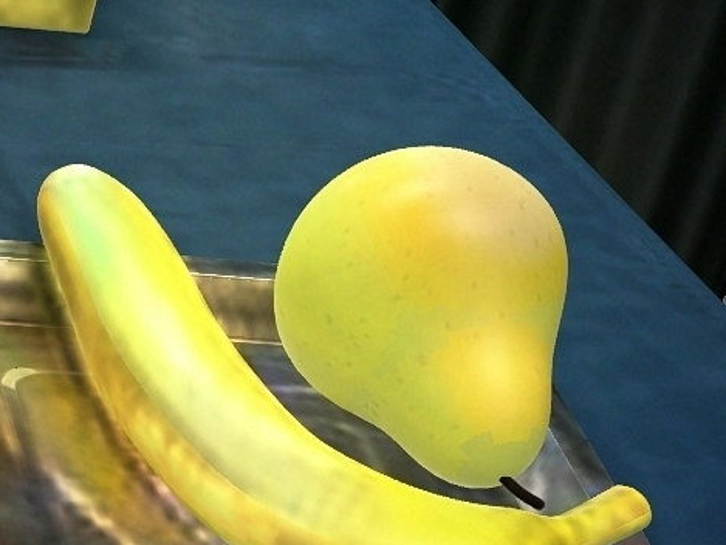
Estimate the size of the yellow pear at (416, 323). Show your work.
True size ≈ 7.6 cm
Endpoints: (404, 449), (434, 147)
Apparent size = √((434 - 404)² + (449 - 147)²) = 303 px
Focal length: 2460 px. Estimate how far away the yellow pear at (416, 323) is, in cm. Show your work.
Depth = focal length · true size / apparent size = 2460 · 7.6 / 303 = 61.7 cm
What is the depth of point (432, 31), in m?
0.891
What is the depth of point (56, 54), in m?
0.801
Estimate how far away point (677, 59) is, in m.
1.057
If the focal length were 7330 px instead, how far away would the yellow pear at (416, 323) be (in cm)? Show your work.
Depth = focal length · true size / apparent size = 7330 · 7.6 / 303 = 183.9 cm
